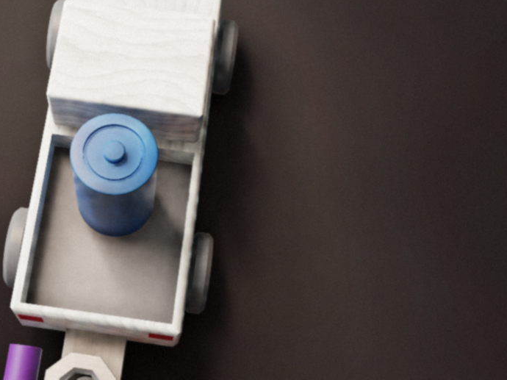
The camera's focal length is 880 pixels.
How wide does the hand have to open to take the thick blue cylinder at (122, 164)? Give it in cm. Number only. 3.1
